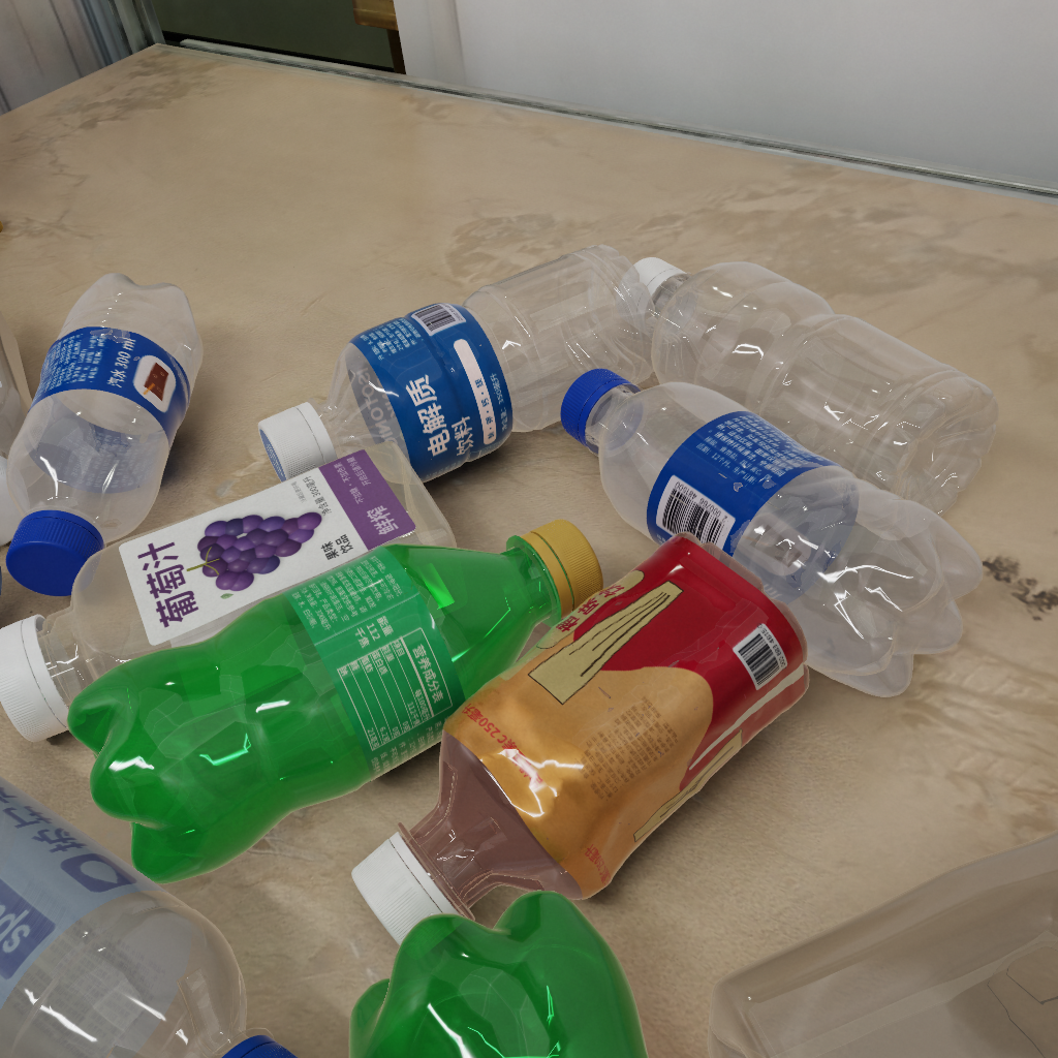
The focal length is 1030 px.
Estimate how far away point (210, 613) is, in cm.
32.6
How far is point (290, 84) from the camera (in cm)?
76.7
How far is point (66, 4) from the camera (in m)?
0.867
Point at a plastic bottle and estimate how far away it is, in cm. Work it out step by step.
Location: (572, 729)
Edges: (428, 896), (758, 577)
Size in pixels = √((758 − 428)² + (896 − 577)²) = 459 px
Physical size ≈ 11.8 cm
Depth = focal length × physical size / size in pixels = 1030 × 11.8 / 459 = 26.5 cm
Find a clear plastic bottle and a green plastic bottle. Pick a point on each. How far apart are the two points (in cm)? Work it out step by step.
Clear plastic bottle: at (867, 633), depth ≈ 29.0 cm
Green plastic bottle: at (404, 664), depth ≈ 28.7 cm
Gap across the image ≈ 13.1 cm
Depth gap = 29.0 − 28.7 = 0.3 cm
Straight-line distance = √(gap across the image² + depth gap²) = √(13.1² + 0.3²) = 13.1 cm
